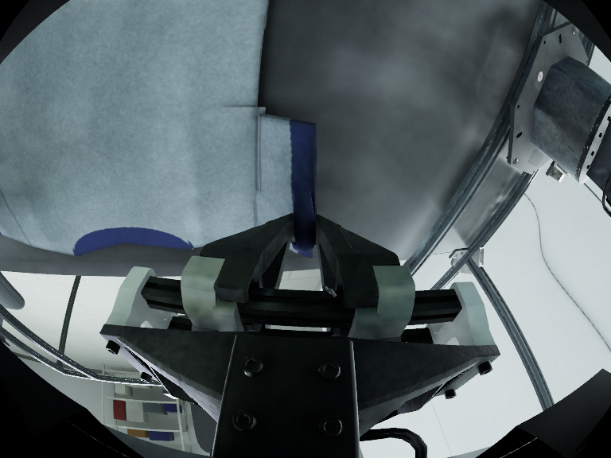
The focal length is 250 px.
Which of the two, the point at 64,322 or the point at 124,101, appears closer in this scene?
the point at 124,101

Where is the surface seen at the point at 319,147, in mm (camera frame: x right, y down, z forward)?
(12, -70, 205)

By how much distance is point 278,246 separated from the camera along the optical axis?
0.12 m

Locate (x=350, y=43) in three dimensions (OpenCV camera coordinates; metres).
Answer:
(0.033, -0.136, 0.143)

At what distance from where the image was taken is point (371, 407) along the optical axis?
0.04 m

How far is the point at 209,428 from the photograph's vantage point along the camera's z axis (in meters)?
1.22

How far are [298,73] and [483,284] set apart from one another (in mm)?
493

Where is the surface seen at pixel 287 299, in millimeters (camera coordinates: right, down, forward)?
(-7, 26, 88)

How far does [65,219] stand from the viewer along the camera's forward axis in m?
0.17

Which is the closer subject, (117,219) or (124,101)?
(124,101)

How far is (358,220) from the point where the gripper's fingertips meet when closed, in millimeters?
137

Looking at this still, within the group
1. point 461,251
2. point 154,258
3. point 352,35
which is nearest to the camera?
point 352,35

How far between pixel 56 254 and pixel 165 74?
10.51 inches

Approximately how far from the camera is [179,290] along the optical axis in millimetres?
89

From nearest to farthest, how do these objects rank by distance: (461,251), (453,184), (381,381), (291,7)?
1. (381,381)
2. (291,7)
3. (453,184)
4. (461,251)

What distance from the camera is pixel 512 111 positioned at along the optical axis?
0.16 m

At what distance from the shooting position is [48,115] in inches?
4.00

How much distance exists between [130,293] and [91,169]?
0.15m

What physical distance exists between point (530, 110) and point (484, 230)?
0.970ft

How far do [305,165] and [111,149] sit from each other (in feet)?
0.51

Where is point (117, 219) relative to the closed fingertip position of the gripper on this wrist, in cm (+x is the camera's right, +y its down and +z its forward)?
(-18.2, -0.1, 2.5)

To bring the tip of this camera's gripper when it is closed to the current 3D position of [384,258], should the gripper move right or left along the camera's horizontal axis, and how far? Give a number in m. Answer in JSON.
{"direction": "right", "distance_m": 0.030}

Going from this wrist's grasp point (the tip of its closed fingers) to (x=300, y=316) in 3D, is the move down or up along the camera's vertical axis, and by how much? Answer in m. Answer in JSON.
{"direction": "down", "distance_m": 0.038}

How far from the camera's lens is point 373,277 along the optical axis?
8.3 centimetres

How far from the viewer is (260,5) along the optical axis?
0.355 feet

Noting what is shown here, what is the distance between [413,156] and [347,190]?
81mm
